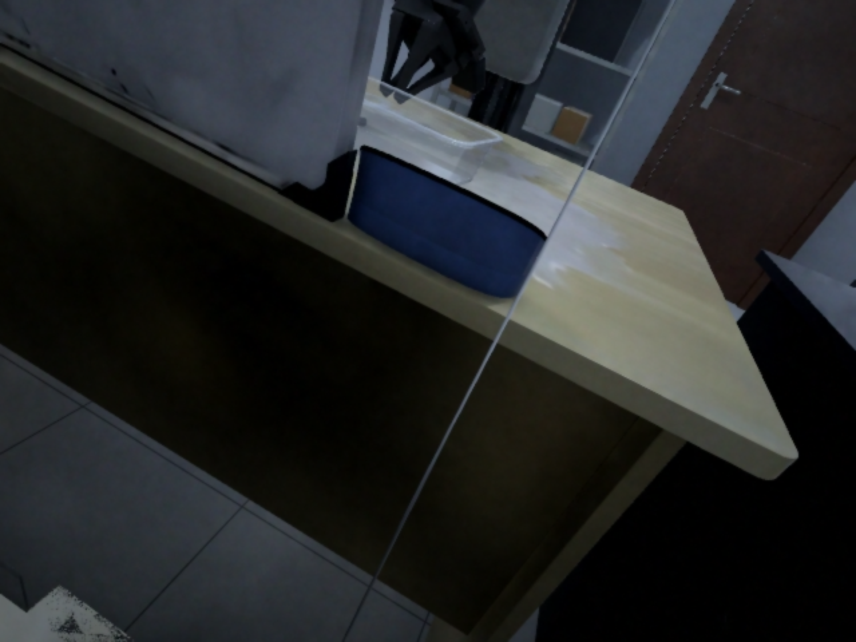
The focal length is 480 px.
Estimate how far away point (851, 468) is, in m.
0.407
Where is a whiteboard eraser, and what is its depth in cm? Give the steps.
Position in the image: (423, 233)
Endpoints: (418, 262), (457, 185)
Span in the image = sqrt((457 - 418)^2 + (262 - 185)^2) = 86 px
True span: about 5.2 cm
Depth = focal length * true span / span in the image = 480 * 5.2 / 86 = 29.0 cm
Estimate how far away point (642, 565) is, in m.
0.653
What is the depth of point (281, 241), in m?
0.406
